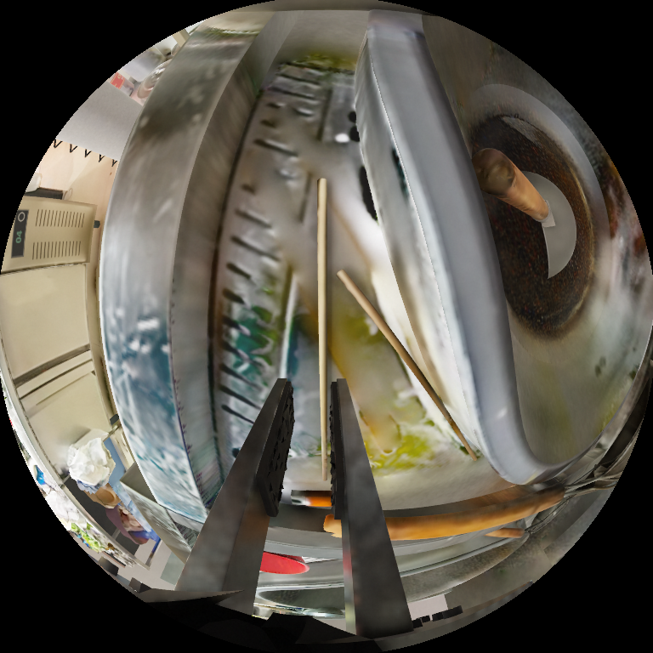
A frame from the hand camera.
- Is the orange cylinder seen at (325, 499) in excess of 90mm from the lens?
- yes
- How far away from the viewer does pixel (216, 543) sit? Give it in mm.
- 25mm
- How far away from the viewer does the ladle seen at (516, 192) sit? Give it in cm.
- 9.3cm
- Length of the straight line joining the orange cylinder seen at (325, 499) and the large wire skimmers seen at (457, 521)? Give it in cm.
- 14.7cm
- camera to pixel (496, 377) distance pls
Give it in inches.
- 4.0in
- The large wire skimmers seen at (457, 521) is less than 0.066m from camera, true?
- no
